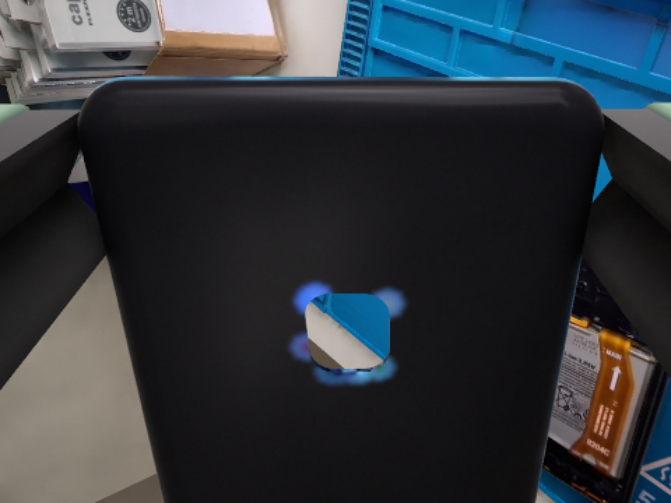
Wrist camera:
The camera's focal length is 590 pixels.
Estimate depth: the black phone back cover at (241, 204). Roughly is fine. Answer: It's roughly 8 cm from the lens.
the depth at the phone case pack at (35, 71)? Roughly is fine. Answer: Maybe 42 cm.
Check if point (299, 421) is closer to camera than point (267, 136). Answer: no
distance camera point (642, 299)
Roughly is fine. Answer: I'd estimate 7 cm.
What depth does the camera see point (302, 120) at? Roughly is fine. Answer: It's 8 cm away.
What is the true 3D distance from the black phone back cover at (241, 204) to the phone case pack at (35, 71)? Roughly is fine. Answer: About 41 cm, straight-line.
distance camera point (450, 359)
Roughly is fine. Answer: I'd say 9 cm.
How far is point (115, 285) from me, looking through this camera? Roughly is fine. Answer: Roughly 9 cm.
